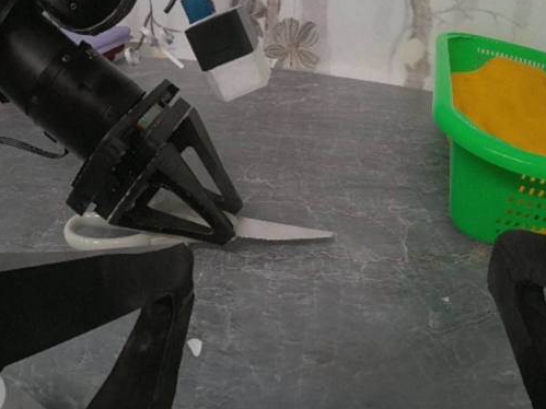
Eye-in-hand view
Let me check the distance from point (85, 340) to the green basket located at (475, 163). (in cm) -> The segment joining point (85, 340) and the green basket located at (475, 163) has a length of 27.8cm.
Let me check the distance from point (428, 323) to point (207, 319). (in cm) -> The segment joining point (428, 323) and point (207, 319) has a length of 13.9cm.
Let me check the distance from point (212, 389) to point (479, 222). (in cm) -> The segment joining point (212, 389) and point (479, 222) has a length of 21.5cm.
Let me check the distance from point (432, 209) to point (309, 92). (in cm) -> The segment joining point (432, 209) and point (309, 92) has a length of 27.4cm.
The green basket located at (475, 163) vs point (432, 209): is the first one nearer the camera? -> Yes.
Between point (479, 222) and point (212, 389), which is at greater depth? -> Seen from the camera, of point (479, 222) and point (212, 389) the further one is point (479, 222).
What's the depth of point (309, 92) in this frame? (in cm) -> Point (309, 92) is at a depth of 50.3cm.
